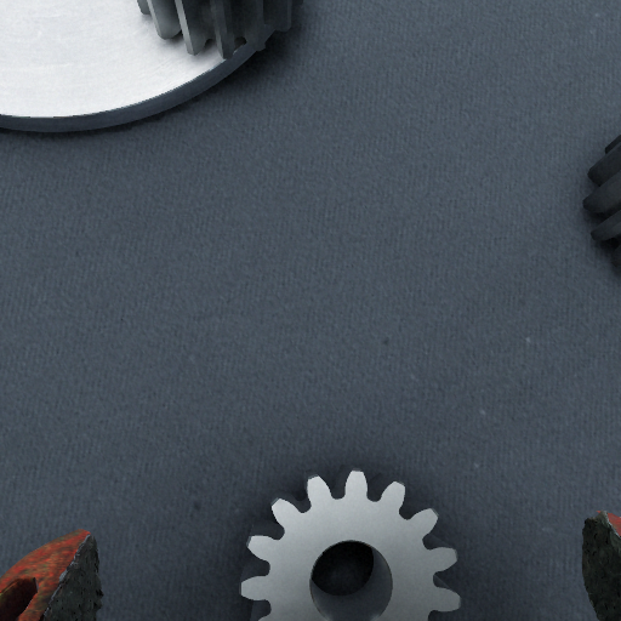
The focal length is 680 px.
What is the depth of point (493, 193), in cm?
17.1
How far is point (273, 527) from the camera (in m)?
0.145
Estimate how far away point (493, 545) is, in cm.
15.4
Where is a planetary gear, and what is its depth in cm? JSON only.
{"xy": [382, 525], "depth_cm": 13.0}
